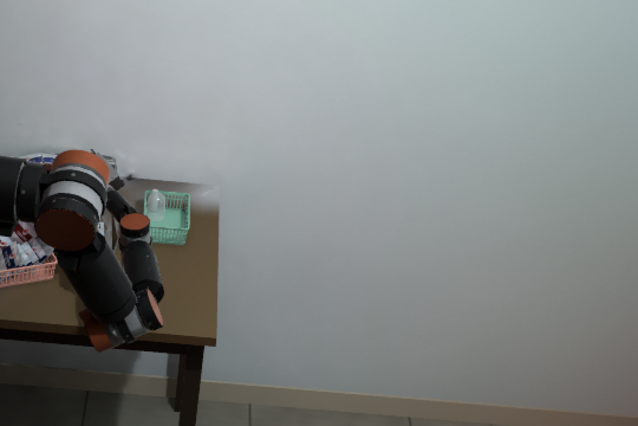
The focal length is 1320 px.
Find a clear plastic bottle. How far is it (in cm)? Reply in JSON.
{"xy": [156, 204], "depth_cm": 345.5}
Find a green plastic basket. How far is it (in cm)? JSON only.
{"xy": [177, 220], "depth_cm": 350.5}
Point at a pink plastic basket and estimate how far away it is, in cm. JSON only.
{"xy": [46, 268], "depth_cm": 322.5}
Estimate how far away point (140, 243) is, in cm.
293.8
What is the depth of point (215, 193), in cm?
367.0
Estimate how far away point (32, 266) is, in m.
3.134
